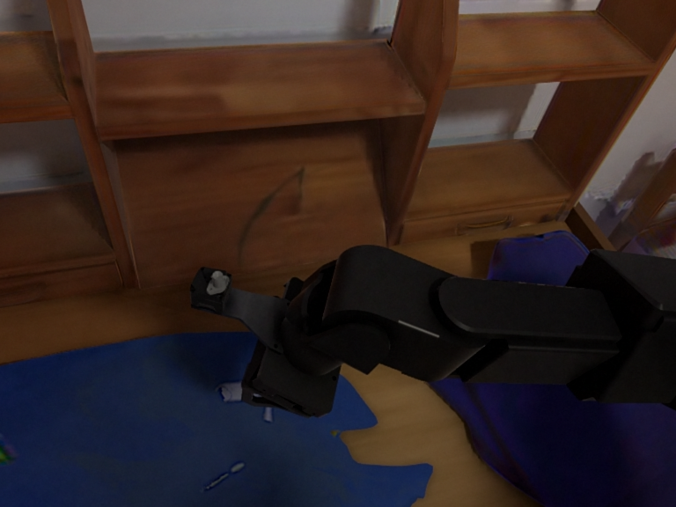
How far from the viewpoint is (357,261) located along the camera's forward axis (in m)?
0.381

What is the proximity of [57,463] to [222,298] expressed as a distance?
0.852ft

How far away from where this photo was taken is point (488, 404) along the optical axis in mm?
620

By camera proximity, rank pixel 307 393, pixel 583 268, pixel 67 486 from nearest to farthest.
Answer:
pixel 307 393, pixel 583 268, pixel 67 486

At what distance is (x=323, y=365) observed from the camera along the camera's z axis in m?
0.416

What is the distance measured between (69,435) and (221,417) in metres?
0.145

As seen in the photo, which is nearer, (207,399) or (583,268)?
(583,268)

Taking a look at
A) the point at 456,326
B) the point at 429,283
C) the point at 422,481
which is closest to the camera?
the point at 456,326

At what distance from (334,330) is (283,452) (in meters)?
0.277

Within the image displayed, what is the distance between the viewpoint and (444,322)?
36.3 cm

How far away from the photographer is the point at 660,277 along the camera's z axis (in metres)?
0.433

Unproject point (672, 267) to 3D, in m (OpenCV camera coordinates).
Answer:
(0.278, 0.011, 0.461)

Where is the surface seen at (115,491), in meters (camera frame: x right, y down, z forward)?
(-0.204, 0.219, 0.506)

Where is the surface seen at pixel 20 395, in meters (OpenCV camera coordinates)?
(-0.335, 0.150, 0.580)

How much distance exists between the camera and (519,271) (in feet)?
2.367

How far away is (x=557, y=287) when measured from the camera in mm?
410

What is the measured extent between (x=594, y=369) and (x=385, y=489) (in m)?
0.262

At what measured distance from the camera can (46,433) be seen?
531mm

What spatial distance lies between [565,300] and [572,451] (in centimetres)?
26.4

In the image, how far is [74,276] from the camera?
665 mm

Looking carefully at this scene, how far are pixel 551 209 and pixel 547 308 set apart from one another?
494mm

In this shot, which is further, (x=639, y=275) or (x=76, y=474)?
(x=76, y=474)

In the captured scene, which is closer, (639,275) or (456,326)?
(456,326)
